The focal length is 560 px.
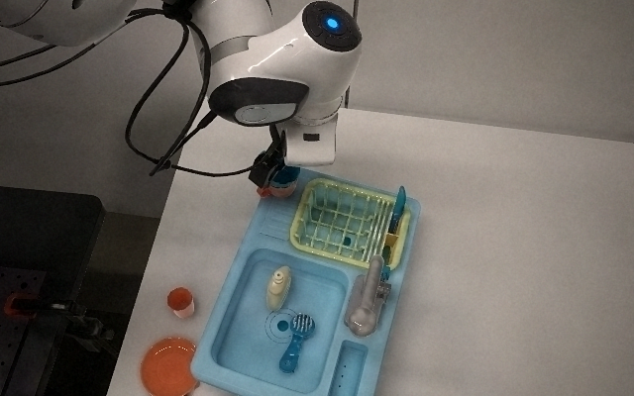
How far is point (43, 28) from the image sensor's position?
0.410m

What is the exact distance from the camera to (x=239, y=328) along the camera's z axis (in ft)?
2.937

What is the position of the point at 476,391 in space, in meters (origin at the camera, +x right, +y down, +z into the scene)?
(0.257, 0.311, 0.896)

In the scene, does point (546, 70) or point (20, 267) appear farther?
point (546, 70)

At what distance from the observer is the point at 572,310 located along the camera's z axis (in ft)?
3.184

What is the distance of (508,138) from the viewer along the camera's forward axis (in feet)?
3.800

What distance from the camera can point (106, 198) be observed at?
1.709 metres

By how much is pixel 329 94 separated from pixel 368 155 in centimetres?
49.6

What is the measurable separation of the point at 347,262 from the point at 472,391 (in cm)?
28.8

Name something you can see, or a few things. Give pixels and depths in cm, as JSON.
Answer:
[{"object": "blue toy utensil", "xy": [400, 200], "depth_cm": 93.8}, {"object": "orange small cup", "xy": [178, 300], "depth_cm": 94.6}, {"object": "yellow dish rack", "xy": [397, 239], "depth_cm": 91.7}, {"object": "blue brush", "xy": [302, 324], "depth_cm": 87.4}, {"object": "grey toy faucet", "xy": [369, 301], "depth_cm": 67.1}]

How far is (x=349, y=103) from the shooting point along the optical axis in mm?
1177

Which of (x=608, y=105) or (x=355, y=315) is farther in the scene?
(x=608, y=105)

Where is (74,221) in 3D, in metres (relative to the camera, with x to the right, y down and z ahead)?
(-0.392, 0.038, 0.905)

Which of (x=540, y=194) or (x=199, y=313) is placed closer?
(x=199, y=313)

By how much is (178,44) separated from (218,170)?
25.9cm

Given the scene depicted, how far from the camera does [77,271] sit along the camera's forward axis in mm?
862

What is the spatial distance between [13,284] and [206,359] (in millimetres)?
313

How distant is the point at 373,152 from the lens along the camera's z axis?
1.130 metres
